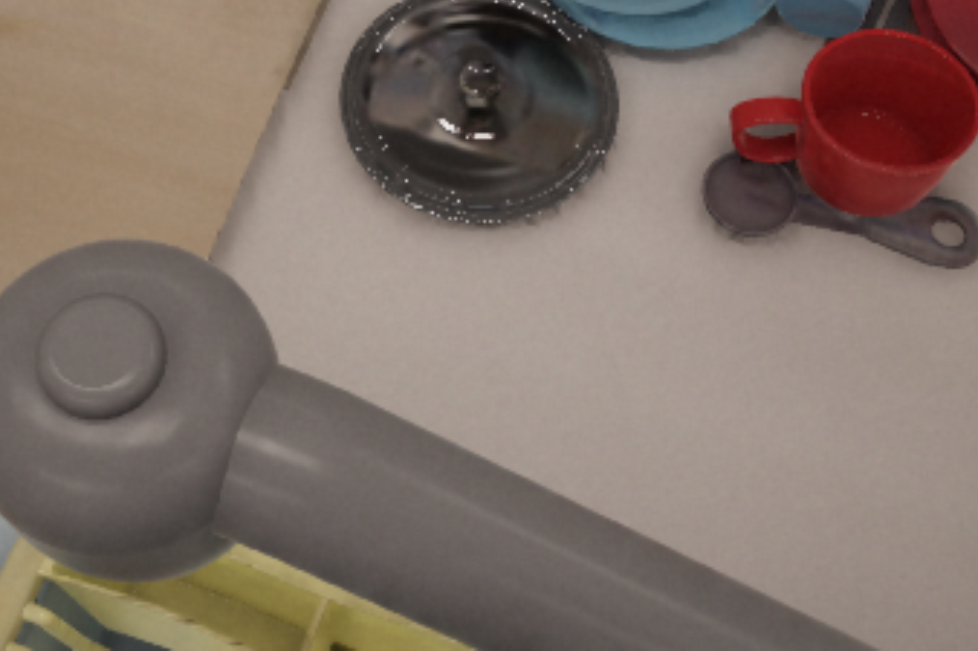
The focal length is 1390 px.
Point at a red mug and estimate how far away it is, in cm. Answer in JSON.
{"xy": [912, 117], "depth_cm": 47.6}
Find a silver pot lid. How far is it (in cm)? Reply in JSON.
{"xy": [507, 143], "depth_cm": 47.2}
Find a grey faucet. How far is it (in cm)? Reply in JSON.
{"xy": [157, 383], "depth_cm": 13.0}
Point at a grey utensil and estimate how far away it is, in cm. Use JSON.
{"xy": [745, 206], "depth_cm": 46.9}
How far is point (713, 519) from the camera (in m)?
0.423
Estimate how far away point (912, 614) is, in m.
0.411
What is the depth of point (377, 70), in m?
0.485
